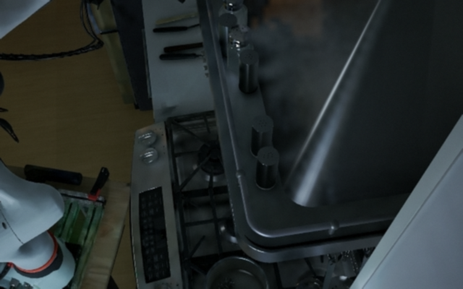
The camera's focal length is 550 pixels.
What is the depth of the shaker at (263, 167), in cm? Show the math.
Physical size ≈ 3.0 cm
Endpoints: (256, 167), (277, 169)
Size in the image = √((277 − 256)² + (169 − 167)²) = 21 px
Distance from the camera = focal length × physical size / size in the image = 550 × 3.0 / 21 = 78.6 cm
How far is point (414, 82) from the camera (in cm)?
76.2
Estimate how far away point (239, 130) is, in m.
0.912
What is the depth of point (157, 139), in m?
1.811
